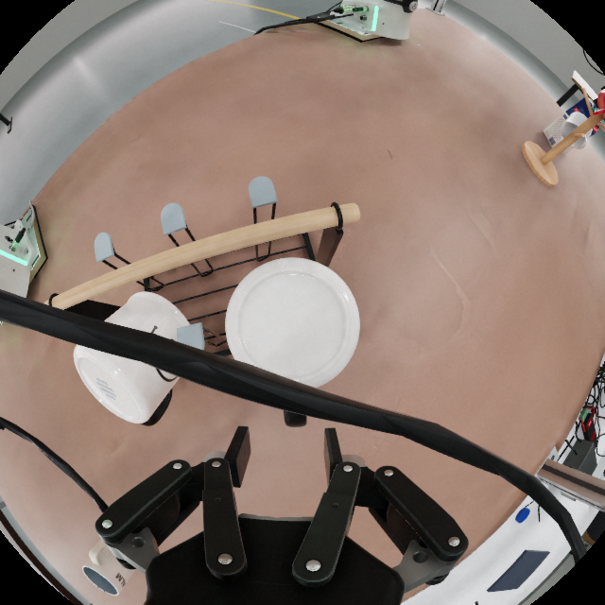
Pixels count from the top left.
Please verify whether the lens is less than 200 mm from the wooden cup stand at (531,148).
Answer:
no
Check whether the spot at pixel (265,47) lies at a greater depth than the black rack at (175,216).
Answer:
yes
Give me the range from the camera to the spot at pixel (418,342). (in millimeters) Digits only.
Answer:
318
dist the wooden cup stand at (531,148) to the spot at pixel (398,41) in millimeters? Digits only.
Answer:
454
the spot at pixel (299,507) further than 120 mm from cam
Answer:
yes
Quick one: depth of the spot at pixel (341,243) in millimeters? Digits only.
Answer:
333
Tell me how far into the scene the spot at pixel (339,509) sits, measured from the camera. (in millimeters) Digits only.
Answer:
74
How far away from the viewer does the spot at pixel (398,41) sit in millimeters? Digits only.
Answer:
422
